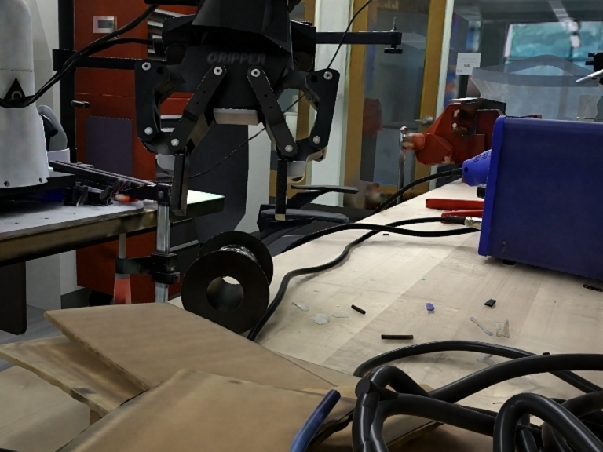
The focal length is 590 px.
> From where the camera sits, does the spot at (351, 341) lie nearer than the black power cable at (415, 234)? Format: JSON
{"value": true}
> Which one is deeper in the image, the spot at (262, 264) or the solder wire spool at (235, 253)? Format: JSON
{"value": "spot at (262, 264)"}
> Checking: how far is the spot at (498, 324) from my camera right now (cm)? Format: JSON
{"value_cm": 38.7}
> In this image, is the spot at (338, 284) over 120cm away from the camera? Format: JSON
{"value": false}
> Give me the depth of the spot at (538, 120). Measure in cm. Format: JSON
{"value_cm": 52.6}
